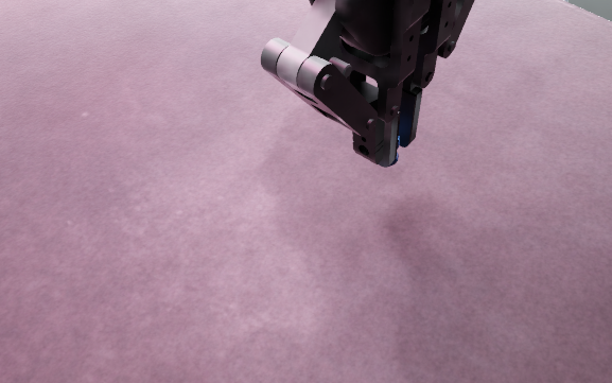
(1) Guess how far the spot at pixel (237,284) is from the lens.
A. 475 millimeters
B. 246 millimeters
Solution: B
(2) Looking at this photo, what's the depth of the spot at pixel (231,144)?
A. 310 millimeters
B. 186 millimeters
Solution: A
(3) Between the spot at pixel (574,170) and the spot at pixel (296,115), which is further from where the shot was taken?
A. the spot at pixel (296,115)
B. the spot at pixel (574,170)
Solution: A
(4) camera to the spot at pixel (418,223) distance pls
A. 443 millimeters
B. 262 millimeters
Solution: B
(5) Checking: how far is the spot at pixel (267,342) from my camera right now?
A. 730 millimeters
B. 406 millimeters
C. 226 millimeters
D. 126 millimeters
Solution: C
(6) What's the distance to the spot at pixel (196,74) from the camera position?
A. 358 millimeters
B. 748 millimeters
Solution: A
